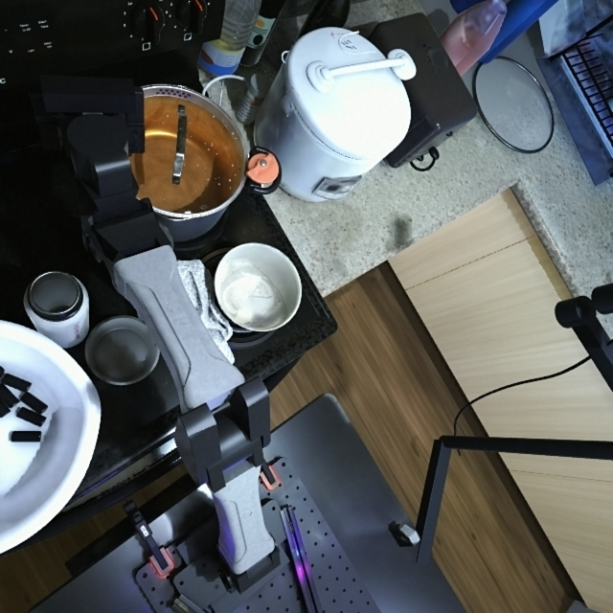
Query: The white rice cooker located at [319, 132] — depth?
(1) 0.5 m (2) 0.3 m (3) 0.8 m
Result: (3)
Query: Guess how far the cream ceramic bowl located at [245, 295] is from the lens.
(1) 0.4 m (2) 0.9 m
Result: (2)
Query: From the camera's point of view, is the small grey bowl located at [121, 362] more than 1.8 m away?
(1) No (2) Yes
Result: (1)
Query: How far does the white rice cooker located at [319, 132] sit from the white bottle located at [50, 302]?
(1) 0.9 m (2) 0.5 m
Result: (2)
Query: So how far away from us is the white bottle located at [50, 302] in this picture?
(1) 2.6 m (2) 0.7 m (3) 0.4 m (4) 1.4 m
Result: (2)
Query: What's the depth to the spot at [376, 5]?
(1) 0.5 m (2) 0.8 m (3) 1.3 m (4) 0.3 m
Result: (3)
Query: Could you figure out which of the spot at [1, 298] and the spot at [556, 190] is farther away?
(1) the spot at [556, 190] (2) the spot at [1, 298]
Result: (1)
